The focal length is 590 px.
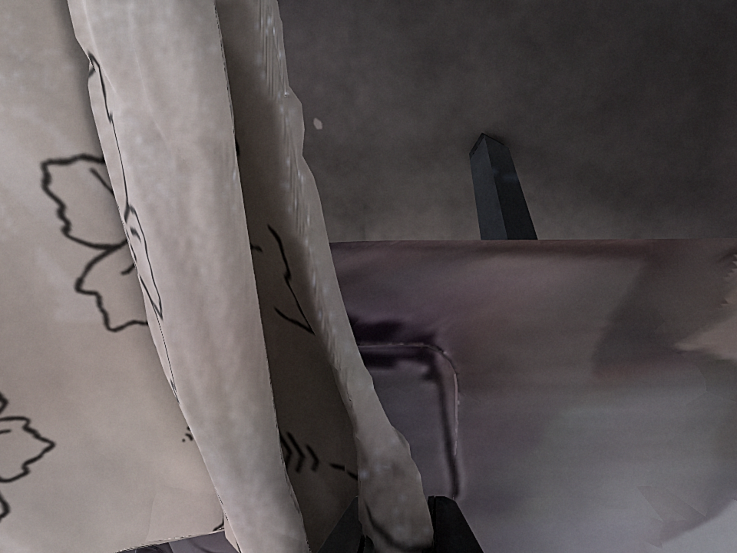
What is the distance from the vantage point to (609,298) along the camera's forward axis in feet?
0.482

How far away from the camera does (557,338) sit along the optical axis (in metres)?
0.136

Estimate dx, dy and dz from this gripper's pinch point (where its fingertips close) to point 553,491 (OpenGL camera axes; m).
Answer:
(0.038, -0.009, -0.042)

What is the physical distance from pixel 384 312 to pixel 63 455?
0.244 feet

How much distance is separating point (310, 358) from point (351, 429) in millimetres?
13

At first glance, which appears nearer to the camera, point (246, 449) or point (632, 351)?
point (246, 449)

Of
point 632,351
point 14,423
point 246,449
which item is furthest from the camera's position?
point 632,351

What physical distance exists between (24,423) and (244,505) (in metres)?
0.057

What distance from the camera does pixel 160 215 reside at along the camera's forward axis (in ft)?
0.199

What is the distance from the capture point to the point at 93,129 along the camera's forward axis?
0.283 feet

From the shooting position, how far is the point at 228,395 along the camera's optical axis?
0.204 feet

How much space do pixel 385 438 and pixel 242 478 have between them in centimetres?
2.1

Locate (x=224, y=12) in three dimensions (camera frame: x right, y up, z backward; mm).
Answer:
(-16, 29, -66)

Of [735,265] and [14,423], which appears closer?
[14,423]

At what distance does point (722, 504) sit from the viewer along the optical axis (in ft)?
0.432

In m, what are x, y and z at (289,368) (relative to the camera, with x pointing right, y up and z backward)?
(-0.013, -0.015, -0.096)

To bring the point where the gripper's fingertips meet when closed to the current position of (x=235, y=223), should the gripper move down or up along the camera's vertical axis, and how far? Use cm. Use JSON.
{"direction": "up", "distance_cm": 4.5}

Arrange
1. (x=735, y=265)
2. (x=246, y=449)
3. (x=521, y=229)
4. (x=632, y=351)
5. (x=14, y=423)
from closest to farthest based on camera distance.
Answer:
(x=246, y=449) < (x=14, y=423) < (x=632, y=351) < (x=735, y=265) < (x=521, y=229)

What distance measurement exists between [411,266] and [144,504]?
0.286ft

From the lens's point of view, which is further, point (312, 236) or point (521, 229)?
point (521, 229)

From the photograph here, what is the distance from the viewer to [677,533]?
13.7 cm

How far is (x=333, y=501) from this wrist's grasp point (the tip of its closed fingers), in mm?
13

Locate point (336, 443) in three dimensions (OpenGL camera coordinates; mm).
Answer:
(-5, -27, -96)

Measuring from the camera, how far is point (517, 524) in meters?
0.140

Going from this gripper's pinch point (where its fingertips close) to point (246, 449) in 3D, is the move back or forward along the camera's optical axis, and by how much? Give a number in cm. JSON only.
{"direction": "back", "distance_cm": 2.8}

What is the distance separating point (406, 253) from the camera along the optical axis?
0.563 ft
